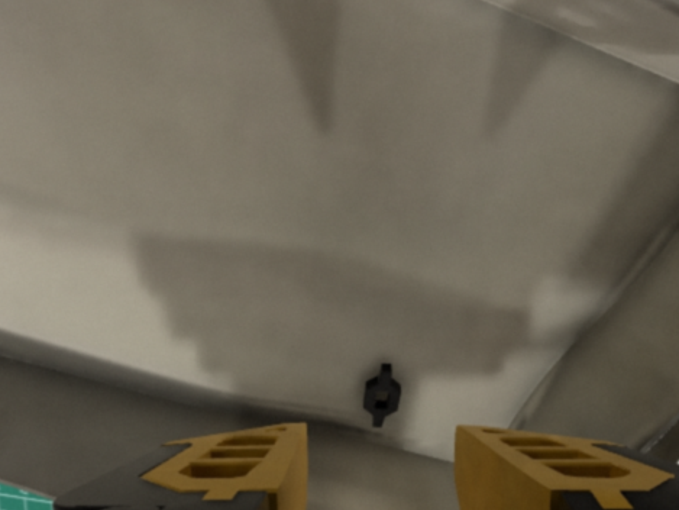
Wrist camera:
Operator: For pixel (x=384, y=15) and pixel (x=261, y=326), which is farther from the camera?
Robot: pixel (x=261, y=326)
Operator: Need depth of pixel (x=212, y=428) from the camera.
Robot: 164 millimeters
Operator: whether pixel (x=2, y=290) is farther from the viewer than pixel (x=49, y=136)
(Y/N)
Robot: Y
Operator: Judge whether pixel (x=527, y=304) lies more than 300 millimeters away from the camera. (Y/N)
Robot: N
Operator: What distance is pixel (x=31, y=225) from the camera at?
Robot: 137 millimeters
